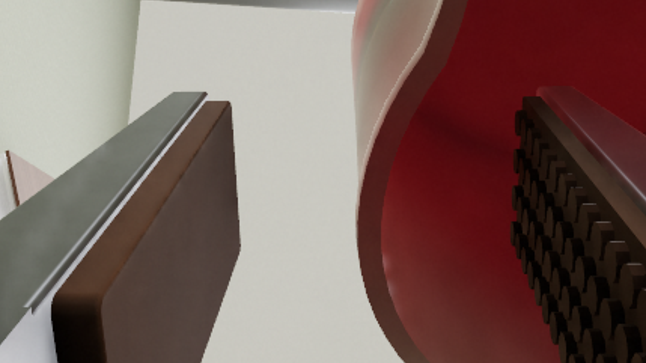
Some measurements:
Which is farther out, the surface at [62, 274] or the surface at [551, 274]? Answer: The surface at [551, 274].
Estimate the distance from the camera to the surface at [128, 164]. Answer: Approximately 0.074 m.
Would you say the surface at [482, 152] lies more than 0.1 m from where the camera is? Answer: Yes.
